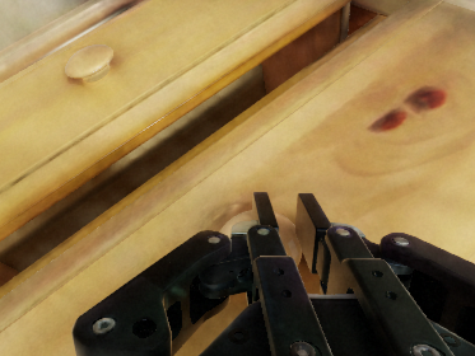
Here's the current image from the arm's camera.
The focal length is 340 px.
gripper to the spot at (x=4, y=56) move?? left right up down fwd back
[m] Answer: Left by 0.297m, up by 0.065m, forward by 0.282m.
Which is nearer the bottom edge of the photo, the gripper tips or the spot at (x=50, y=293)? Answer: The spot at (x=50, y=293).
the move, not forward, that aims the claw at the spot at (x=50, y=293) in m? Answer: Left by 0.131m, down by 0.060m.
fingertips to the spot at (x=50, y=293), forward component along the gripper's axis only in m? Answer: 0.009m.
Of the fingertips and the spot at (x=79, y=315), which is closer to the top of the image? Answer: The fingertips.
